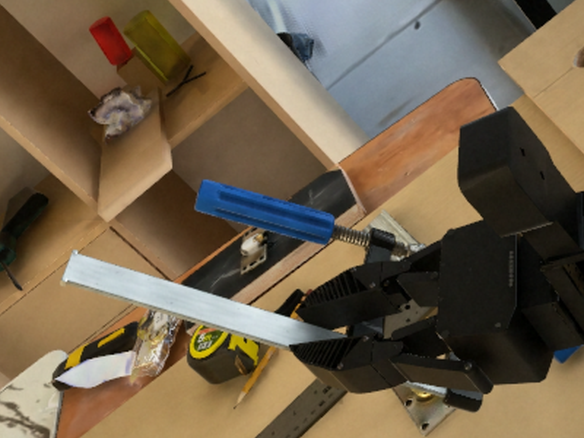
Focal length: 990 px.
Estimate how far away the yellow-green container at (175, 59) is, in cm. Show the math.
Physical size ≈ 15.0 cm
Edges: (133, 18), (180, 72)
Size in pixels = √((180 − 133)² + (72 − 18)²) = 72 px
Distance = focal length × physical size ÷ size in pixels = 990 × 15.0 ÷ 72 = 206.2 cm
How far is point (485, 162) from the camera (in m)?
0.46
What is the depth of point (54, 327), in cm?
198.8
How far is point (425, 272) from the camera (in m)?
0.59
